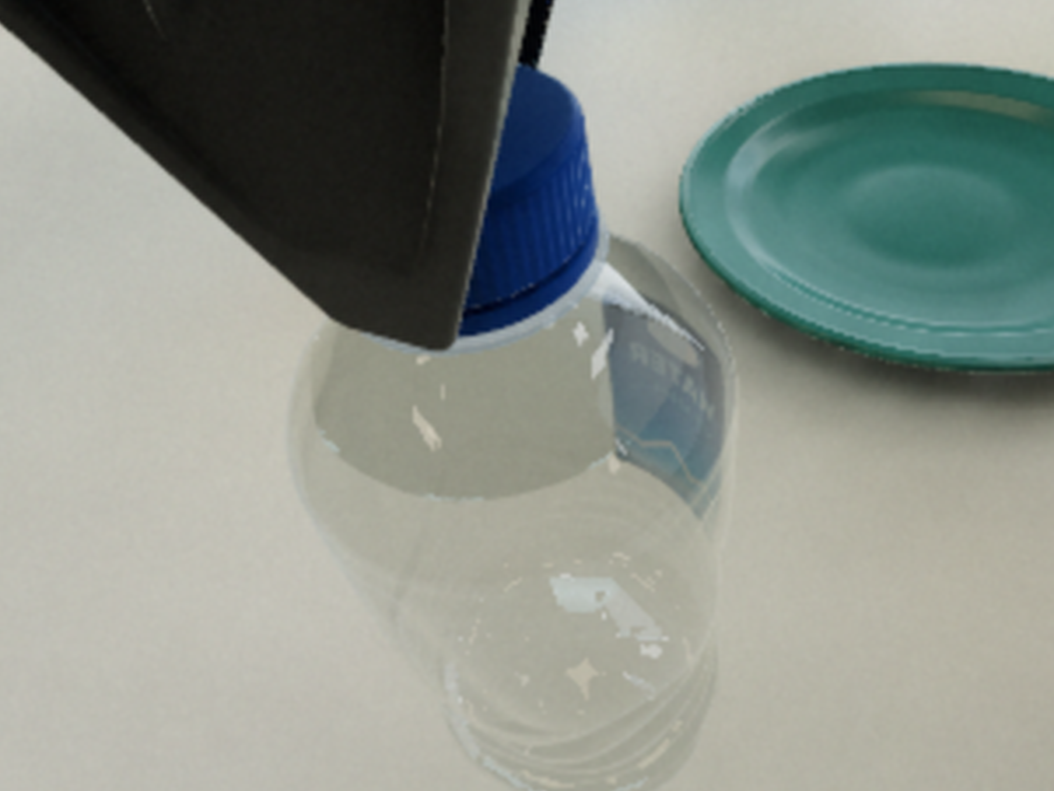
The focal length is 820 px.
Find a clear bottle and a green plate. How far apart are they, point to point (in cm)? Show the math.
Clear bottle: pixel (509, 537), depth ~ 8.7 cm
Green plate: pixel (1048, 194), depth ~ 28.3 cm
Gap across the image ~ 20.5 cm
Depth gap = 28.3 - 8.7 = 19.6 cm
Distance = sqrt(gap across the image**2 + depth gap**2) = sqrt(20.5**2 + 19.6**2) = 28.4 cm
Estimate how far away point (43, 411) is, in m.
0.293
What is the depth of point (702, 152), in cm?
31.5
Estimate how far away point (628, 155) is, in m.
0.348
